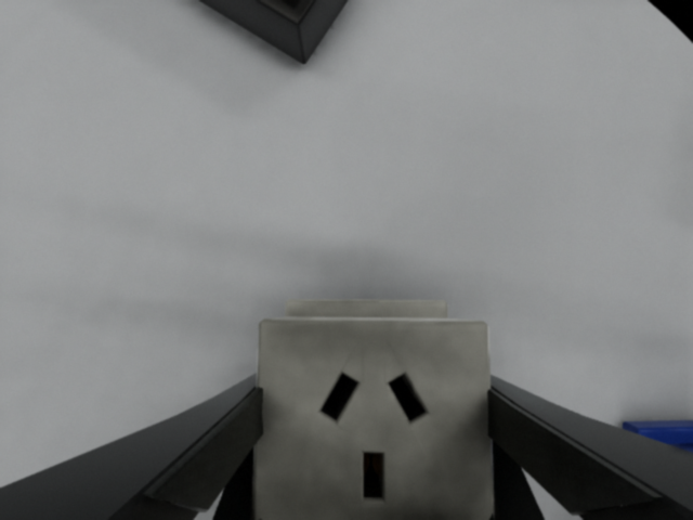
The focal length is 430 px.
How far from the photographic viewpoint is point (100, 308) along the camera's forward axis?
15.0 centimetres

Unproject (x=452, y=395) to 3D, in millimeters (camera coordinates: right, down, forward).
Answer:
(20, 26, 83)

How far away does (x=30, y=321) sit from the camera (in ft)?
0.489

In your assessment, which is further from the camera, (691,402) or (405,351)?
(691,402)

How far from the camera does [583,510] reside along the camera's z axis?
0.170ft

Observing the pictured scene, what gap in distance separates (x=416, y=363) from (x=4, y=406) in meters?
0.148

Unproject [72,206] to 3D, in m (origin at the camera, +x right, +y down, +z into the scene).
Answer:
(-0.098, -0.019, 0.153)

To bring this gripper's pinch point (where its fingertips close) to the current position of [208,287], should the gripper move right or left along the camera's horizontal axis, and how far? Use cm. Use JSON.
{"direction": "left", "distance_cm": 5.4}

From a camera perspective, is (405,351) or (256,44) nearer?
(405,351)

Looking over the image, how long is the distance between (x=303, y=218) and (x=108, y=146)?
75mm

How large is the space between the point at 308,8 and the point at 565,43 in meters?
0.098

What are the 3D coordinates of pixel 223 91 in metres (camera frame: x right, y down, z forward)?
(-0.045, -0.062, 0.157)

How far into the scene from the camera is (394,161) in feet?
0.512

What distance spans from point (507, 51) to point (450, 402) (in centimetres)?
13.7

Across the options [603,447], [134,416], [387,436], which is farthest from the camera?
[134,416]

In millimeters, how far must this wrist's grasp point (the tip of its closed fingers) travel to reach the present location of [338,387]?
8

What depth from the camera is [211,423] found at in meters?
0.062

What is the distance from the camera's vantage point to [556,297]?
15.3 centimetres

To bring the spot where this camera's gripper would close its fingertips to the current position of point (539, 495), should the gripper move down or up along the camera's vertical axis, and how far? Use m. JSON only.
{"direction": "down", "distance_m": 0.049}

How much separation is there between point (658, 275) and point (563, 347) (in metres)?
0.043

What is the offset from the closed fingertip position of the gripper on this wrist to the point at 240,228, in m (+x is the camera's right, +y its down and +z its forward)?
(-0.043, -0.043, 0.051)

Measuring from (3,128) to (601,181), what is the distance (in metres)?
0.217

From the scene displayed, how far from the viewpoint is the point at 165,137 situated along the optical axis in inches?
6.11

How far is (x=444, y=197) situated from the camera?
0.509 feet

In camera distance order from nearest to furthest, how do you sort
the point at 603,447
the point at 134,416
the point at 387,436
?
the point at 603,447 → the point at 387,436 → the point at 134,416

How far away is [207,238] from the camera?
15.2 centimetres

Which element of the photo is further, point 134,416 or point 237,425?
point 134,416
